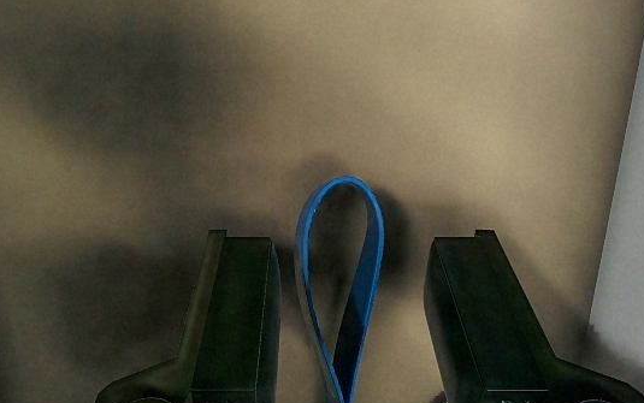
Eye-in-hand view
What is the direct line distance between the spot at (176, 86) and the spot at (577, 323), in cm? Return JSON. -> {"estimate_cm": 13.3}
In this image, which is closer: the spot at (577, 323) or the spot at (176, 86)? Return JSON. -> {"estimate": "spot at (176, 86)"}
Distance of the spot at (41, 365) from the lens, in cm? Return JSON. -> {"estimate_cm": 16.8}
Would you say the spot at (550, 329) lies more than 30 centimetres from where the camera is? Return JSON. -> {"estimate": false}
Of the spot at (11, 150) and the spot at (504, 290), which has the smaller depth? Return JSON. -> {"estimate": "spot at (504, 290)"}
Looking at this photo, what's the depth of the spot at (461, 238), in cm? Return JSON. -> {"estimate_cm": 13.7}
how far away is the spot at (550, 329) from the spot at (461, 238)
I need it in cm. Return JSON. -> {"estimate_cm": 5.5}
